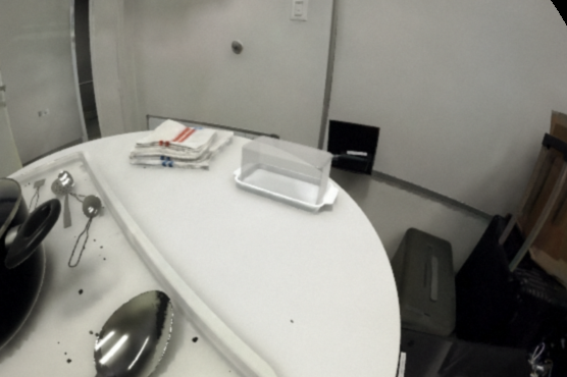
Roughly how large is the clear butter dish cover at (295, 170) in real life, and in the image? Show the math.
Physical span: about 14.4 cm
Opposite edges: (241, 156), (328, 180)
Span in pixels = sqrt((328 - 241)^2 + (180 - 156)^2) = 90 px
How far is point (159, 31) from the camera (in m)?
1.12
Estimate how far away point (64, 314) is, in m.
0.20
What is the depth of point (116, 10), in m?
1.04
